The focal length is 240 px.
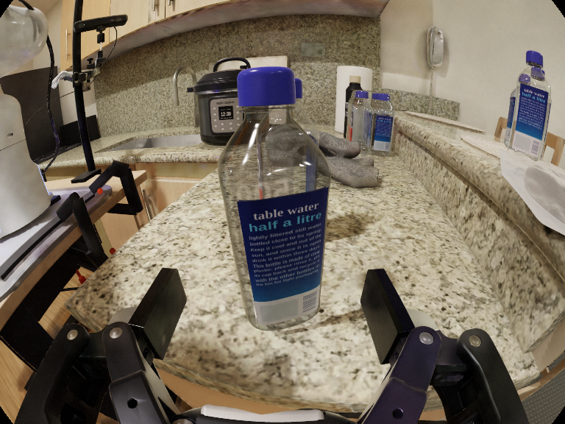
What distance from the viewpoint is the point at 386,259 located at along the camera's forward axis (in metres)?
0.245

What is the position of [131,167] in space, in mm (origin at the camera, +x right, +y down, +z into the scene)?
(-602, -177, 796)

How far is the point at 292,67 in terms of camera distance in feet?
3.362

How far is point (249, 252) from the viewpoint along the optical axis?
0.126m

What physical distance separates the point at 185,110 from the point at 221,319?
4.497ft

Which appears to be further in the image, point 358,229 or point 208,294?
point 358,229

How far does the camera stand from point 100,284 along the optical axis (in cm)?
20.1

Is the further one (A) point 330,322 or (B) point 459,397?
(A) point 330,322

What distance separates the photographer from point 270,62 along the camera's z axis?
3.293 feet

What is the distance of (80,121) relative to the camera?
1.596 feet

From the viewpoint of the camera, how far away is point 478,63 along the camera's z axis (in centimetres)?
77.1

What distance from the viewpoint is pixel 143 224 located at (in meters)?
0.928

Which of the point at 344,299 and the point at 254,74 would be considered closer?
the point at 254,74

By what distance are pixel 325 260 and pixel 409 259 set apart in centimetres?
10.0

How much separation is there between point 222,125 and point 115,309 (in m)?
0.615

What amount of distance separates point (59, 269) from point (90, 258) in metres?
0.121

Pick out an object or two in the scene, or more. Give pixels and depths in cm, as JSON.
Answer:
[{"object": "small bottle", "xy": [291, 236], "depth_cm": 12.6}, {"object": "clear water bottle", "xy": [522, 130], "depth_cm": 19.8}, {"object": "plastic bag", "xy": [537, 181], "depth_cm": 10.0}]

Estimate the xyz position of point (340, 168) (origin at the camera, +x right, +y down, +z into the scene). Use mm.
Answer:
(112, -83, 436)
